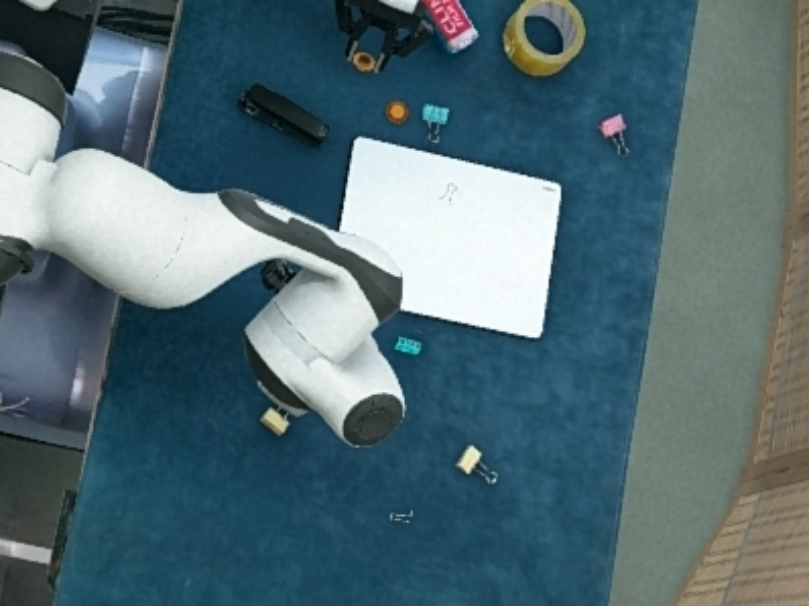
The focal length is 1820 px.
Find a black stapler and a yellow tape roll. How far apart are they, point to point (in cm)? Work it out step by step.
Black stapler: pixel (259, 100), depth ≈ 235.3 cm
Yellow tape roll: pixel (513, 41), depth ≈ 248.2 cm
Offset in the image plane ≈ 34.9 cm
Depth offset = 248.2 - 235.3 = 12.9 cm
Straight-line distance = sqrt(offset in the image plane^2 + depth offset^2) = sqrt(34.9^2 + 12.9^2) = 37.2 cm
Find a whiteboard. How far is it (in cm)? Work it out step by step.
Position in the image: (507, 212)
Edge pixels: (339, 214), (554, 260)
Size in the image = sqrt((554 - 339)^2 + (260 - 214)^2) = 220 px
Real size ≈ 30.2 cm
Distance from the camera = focal length * real size / size in the image = 1820 * 30.2 / 220 = 249.8 cm
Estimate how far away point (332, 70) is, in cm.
244.2
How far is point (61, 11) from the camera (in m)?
2.339
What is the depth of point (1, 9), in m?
2.427
